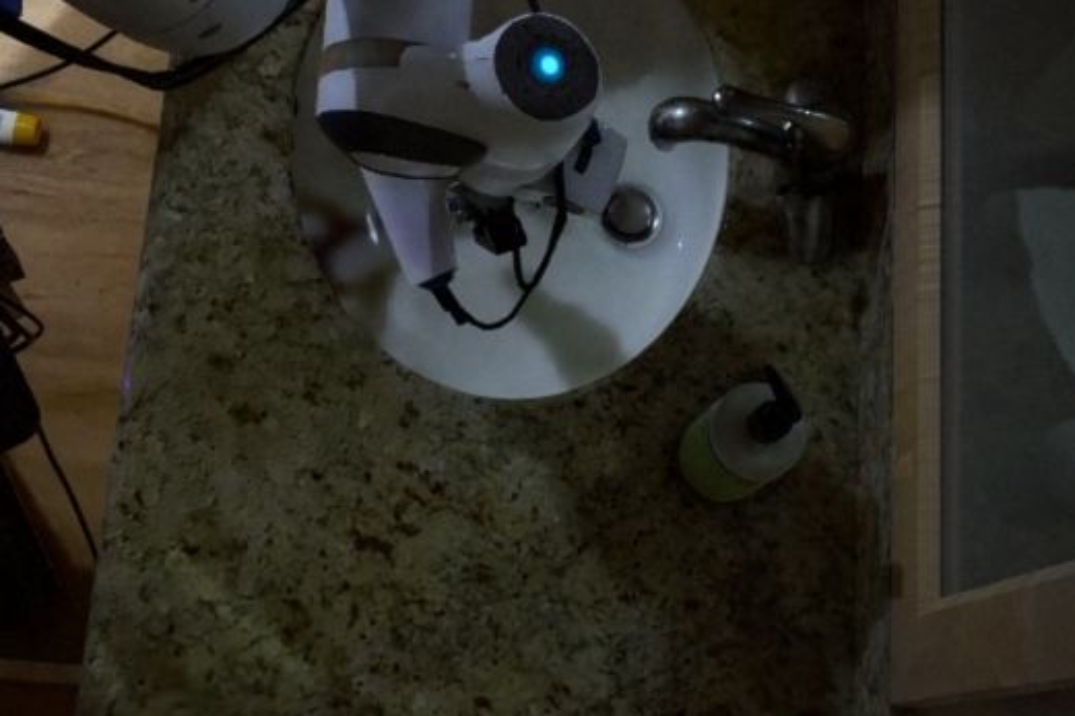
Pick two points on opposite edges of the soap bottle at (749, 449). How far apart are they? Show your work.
True size: about 6.3 cm
Edges: (716, 404), (771, 478)
Size in the image = sqrt((771 - 716)^2 + (478 - 404)^2) = 92 px
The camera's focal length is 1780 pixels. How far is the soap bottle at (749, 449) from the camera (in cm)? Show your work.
Distance = focal length * true size / size in the image = 1780 * 6.3 / 92 = 121.9 cm
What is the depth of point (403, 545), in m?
1.28
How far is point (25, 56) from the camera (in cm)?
220.7
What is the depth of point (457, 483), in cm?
129.8
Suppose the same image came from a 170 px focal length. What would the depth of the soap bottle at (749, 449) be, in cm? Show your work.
Distance = focal length * true size / size in the image = 170 * 6.3 / 92 = 11.6 cm
